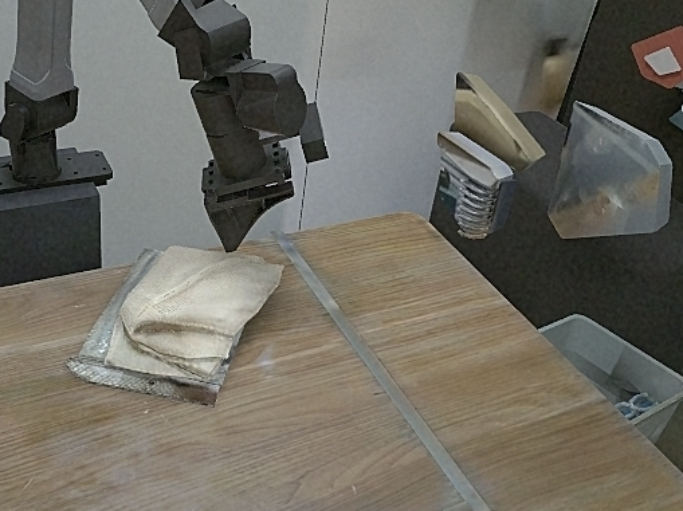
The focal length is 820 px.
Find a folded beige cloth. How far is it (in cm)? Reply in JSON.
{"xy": [183, 302], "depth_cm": 86.9}
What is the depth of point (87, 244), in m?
1.148
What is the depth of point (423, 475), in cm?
77.0
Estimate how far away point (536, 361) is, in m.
0.927
